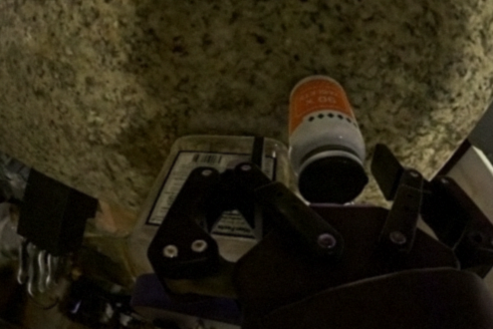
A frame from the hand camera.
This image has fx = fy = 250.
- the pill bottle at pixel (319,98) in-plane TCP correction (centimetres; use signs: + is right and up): +0.0, +3.2
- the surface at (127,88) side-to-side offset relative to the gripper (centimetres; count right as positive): -18.1
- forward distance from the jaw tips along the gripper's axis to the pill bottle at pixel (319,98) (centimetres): 1.3
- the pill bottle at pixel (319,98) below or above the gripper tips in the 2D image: above
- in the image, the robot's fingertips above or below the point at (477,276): above
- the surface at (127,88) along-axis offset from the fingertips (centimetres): 6.5
